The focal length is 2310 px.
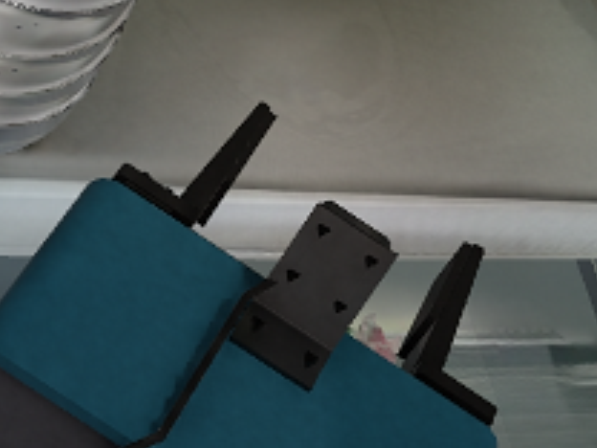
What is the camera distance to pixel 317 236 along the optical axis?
0.648 metres

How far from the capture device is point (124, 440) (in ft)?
1.981

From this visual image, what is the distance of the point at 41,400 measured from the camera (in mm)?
606

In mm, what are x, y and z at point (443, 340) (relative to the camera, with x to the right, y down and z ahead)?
(44, 35, 702)

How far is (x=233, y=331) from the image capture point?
643mm

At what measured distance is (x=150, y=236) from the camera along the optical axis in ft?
2.151

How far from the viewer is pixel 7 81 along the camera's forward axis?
901mm

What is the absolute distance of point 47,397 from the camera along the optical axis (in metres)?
0.604

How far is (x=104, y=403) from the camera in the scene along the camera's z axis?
60.7 cm

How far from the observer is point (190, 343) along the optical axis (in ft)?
2.085

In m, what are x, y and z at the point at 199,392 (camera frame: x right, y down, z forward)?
(-0.027, 0.045, 0.625)

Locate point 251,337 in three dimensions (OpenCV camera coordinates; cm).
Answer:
(-1.3, 3.1, 64.5)
